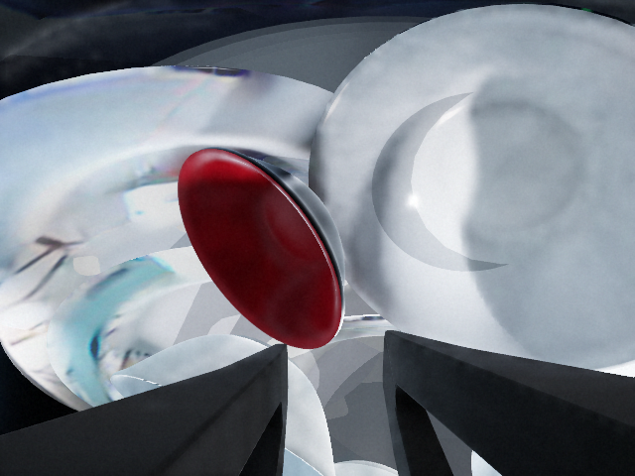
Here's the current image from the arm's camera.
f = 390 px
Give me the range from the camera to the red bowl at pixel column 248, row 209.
7.4 inches
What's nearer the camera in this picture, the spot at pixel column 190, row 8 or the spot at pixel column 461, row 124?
the spot at pixel column 190, row 8
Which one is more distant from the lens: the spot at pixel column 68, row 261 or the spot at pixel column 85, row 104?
the spot at pixel column 68, row 261
